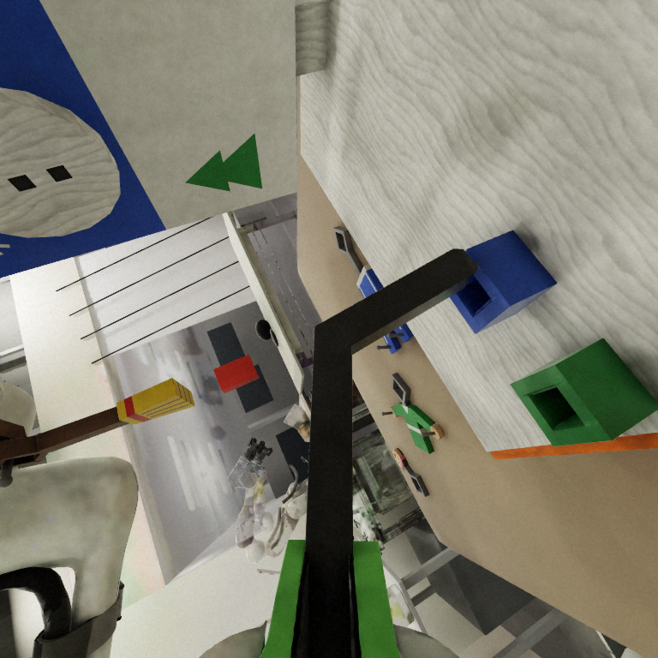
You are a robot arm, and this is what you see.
Could you tell me how far to the left or right the broom is from the fingers, in cm? Return JSON. Positive means right. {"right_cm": -13.8}
How far away from the viewer does the broom sit, in cm? Return JSON. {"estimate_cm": 15.2}
